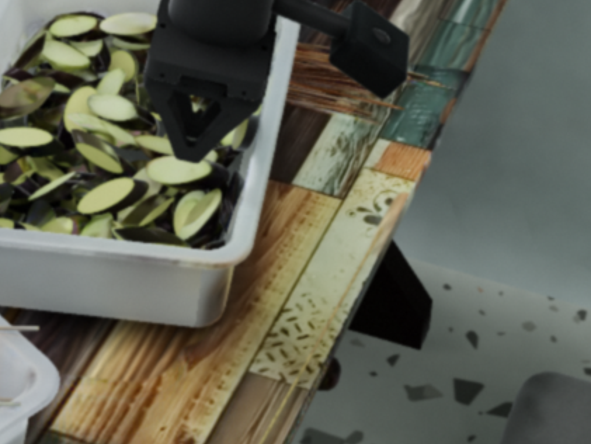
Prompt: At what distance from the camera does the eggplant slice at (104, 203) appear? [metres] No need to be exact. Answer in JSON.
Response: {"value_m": 1.2}

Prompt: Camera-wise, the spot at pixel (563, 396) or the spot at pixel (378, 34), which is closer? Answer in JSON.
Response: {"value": "spot at pixel (378, 34)"}

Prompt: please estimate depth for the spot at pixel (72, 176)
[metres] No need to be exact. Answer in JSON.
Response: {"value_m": 1.2}

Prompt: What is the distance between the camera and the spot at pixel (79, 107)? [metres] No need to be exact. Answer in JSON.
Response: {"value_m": 1.3}

